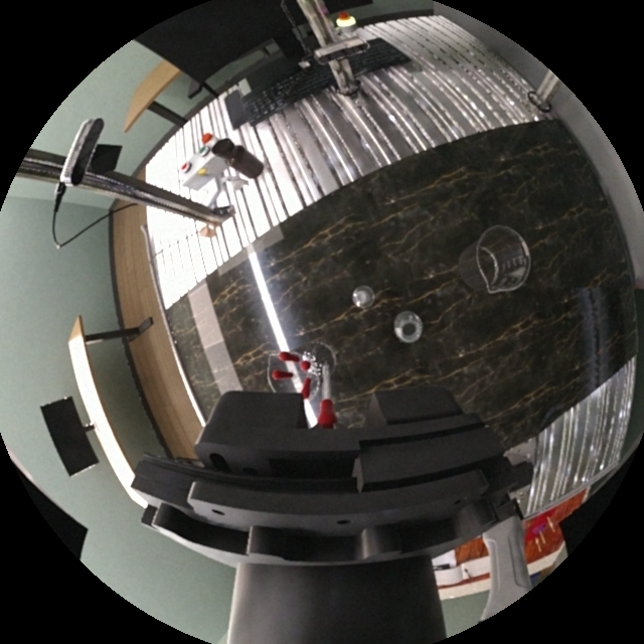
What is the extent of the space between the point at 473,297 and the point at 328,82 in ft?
1.872

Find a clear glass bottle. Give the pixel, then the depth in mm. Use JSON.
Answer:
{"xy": [413, 330], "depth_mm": 350}

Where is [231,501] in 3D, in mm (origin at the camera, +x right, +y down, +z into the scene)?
(-13, 26, 25)

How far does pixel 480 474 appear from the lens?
27 mm

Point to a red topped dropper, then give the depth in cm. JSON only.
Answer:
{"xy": [324, 417], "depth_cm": 14.2}

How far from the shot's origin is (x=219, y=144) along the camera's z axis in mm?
324

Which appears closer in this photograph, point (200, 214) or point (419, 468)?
point (419, 468)

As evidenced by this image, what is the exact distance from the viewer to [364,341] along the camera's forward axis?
1.336 feet

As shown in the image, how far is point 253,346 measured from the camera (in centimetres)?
48.3

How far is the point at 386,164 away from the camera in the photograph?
1.166 ft

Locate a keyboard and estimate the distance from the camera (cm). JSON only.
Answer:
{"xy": [316, 76], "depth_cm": 34.2}

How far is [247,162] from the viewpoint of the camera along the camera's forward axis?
0.378m

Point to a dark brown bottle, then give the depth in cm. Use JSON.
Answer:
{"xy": [245, 167], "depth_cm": 38.7}

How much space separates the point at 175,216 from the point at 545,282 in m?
0.893

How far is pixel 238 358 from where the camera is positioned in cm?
49.9

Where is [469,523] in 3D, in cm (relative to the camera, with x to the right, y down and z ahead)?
(2.7, 3.8, 2.6)

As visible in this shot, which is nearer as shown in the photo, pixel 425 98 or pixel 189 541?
pixel 189 541

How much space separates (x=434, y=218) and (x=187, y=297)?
1.914 feet

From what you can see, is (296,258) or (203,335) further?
(203,335)

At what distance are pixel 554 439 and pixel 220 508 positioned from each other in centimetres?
64.0

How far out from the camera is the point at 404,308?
380mm

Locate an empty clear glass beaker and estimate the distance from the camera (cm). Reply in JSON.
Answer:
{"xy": [489, 259], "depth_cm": 31.8}
